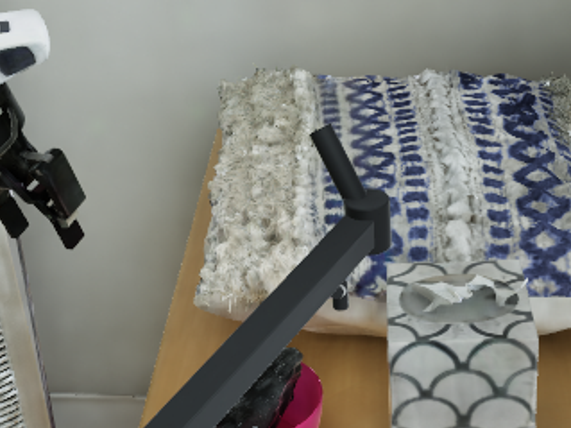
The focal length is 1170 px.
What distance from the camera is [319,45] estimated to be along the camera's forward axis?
5.569 ft

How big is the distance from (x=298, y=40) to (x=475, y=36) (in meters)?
0.248

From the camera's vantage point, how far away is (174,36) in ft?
5.603

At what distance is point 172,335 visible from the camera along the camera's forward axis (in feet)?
3.748

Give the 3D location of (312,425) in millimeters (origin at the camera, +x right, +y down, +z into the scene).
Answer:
(22, 169, 939)

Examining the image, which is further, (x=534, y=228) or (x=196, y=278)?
(x=196, y=278)

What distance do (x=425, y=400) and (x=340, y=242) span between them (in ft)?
0.978

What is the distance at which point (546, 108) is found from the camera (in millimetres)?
1272

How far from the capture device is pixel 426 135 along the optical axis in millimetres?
1171

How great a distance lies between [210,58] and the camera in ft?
5.640

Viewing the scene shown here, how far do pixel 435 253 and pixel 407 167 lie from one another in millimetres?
115

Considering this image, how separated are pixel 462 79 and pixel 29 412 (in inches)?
26.82

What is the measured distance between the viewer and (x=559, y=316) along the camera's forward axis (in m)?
1.038

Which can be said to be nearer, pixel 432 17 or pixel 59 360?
pixel 432 17

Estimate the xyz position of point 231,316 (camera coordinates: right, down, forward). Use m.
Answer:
(-0.048, 0.091, 1.044)

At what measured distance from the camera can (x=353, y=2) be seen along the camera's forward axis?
166.4 cm

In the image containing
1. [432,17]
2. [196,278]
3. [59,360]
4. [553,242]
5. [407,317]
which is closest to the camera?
[407,317]

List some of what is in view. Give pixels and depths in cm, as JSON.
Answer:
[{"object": "white tissue", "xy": [432, 294], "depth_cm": 91.2}]
